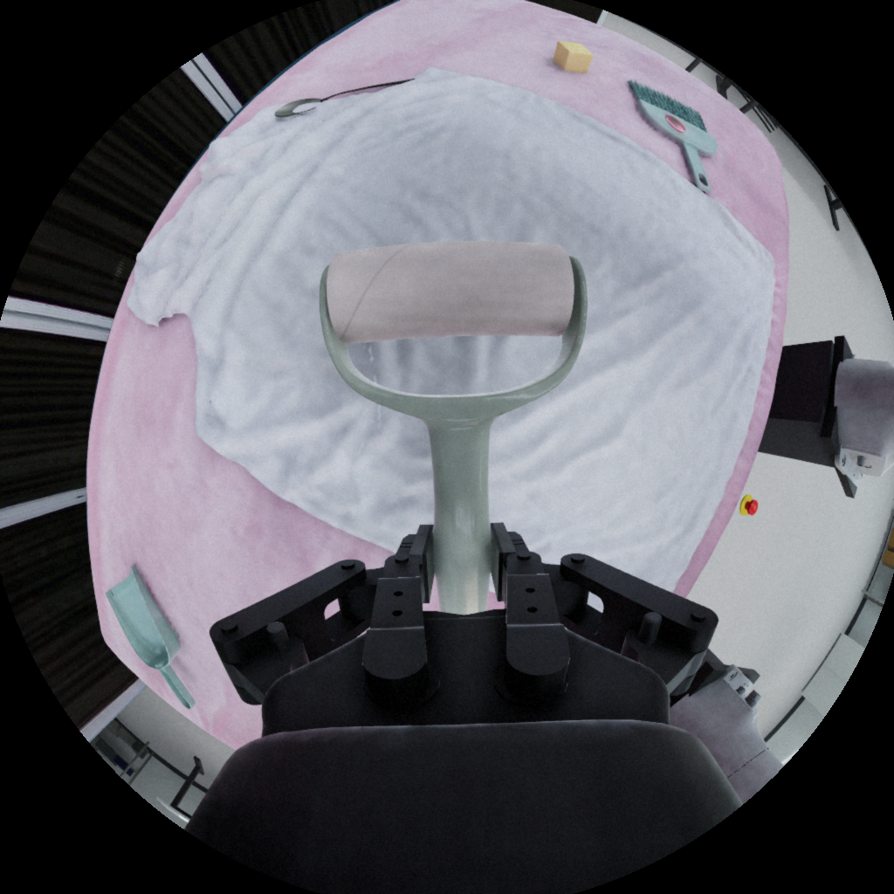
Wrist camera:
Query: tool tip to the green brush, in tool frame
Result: 247 mm to the right, 312 mm up and 71 mm forward.
